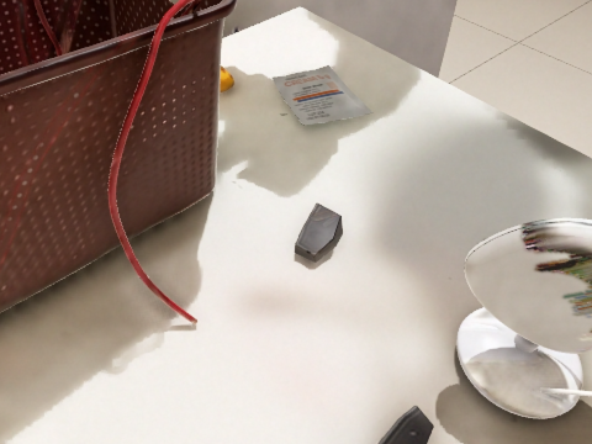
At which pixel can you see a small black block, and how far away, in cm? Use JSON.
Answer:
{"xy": [322, 225], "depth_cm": 33.9}

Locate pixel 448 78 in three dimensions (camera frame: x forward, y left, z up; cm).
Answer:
(180.6, -52.0, 49.2)

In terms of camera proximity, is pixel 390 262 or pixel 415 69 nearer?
pixel 390 262

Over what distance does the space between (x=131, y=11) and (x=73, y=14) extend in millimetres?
53

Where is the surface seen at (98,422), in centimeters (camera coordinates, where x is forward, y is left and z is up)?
(26.1, 10.1, -10.3)

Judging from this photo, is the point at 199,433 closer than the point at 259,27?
Yes

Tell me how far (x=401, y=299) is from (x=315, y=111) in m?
0.186

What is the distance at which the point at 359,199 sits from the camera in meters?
0.371

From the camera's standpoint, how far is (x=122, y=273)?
0.325 metres

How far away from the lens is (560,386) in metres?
0.268

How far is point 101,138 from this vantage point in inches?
10.34

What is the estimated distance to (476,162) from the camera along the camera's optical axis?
1.306 ft

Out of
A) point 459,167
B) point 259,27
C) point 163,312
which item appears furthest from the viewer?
point 259,27

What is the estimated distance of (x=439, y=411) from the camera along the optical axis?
26.9 cm

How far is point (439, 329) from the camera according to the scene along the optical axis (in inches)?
11.85

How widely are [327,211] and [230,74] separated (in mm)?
184

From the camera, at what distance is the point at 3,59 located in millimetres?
364

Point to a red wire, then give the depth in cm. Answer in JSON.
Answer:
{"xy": [120, 147], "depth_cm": 25.0}

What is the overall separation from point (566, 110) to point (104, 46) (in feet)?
5.762
